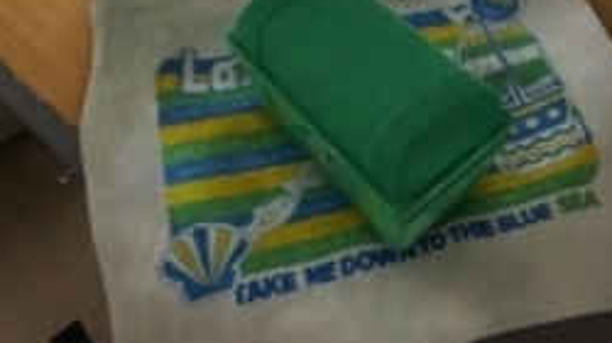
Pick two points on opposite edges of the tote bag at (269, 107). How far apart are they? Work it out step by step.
Real span ≈ 35.3 cm
Opposite edges: (83, 157), (597, 19)
Apparent span = √((597 − 83)² + (157 − 19)²) = 532 px
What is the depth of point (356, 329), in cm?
27.3
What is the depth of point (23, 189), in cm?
135.3
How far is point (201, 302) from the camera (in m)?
0.284
